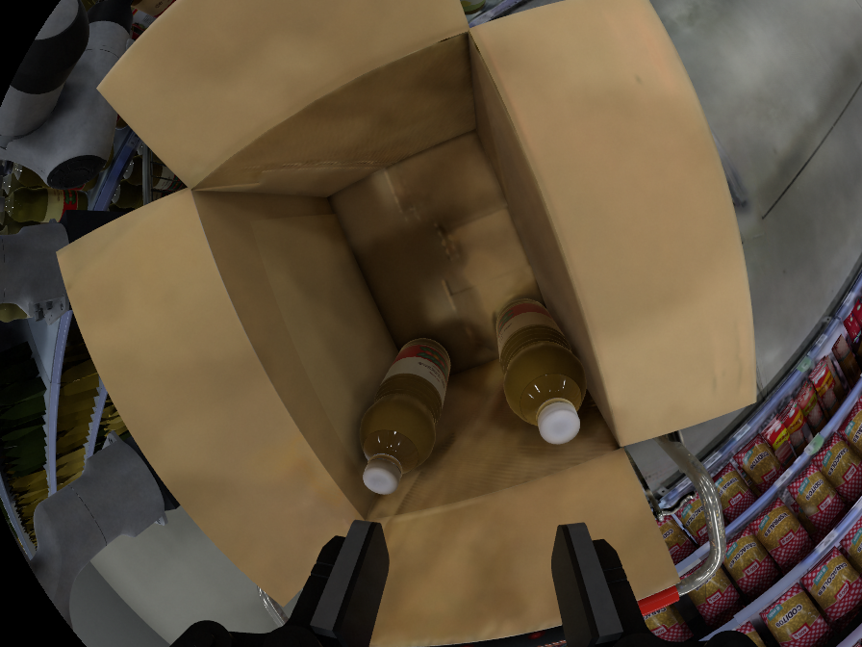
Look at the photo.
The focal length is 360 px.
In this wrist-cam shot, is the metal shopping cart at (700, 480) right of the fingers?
yes

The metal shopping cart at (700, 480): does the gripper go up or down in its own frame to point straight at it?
down

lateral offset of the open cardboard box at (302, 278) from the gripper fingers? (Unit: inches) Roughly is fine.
7 inches left

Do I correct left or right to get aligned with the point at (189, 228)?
left

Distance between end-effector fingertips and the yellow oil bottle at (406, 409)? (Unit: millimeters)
approximately 251 millimeters

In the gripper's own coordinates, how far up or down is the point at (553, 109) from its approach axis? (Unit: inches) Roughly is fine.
6 inches up

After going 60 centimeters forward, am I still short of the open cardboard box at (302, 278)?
no

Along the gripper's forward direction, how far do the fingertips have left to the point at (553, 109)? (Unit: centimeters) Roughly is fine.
approximately 14 centimeters

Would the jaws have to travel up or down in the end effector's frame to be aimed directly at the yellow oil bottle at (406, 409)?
down

